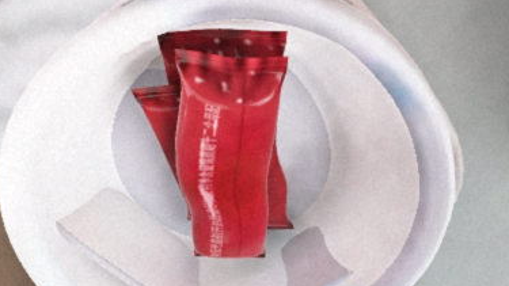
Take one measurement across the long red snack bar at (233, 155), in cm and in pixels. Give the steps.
Real span ~ 3.9 cm
Endpoints: (176, 152), (271, 158)
Span in the image = sqrt((271 - 176)**2 + (158 - 152)**2) = 95 px
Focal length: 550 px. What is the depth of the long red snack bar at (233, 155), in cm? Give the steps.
Distance = focal length * real span / span in the image = 550 * 3.9 / 95 = 22.6 cm
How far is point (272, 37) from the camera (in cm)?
20.8
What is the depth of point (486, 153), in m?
0.302
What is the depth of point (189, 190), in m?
0.238
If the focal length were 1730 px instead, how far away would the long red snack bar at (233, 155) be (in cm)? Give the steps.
Distance = focal length * real span / span in the image = 1730 * 3.9 / 95 = 71.0 cm
